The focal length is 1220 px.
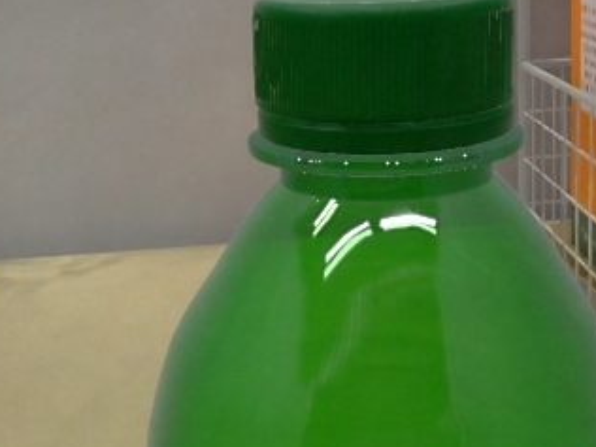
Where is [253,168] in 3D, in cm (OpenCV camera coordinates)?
(-2.0, -2.5, 55.3)

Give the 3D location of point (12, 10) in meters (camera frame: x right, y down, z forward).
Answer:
(-0.122, -0.091, 0.524)

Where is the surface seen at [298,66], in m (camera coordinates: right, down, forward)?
(0.000, -0.017, 0.130)

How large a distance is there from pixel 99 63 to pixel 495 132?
1.375ft

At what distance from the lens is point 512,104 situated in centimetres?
13.8

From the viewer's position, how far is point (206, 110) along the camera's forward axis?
54.3 centimetres

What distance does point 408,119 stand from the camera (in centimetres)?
12.7

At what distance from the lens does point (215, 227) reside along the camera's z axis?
0.56 m

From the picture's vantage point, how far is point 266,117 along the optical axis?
13.7cm

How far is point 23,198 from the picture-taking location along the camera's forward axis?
1.791 feet

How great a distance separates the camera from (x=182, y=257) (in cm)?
54.3

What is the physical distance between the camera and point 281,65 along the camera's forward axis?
0.13m

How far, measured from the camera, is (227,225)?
558mm
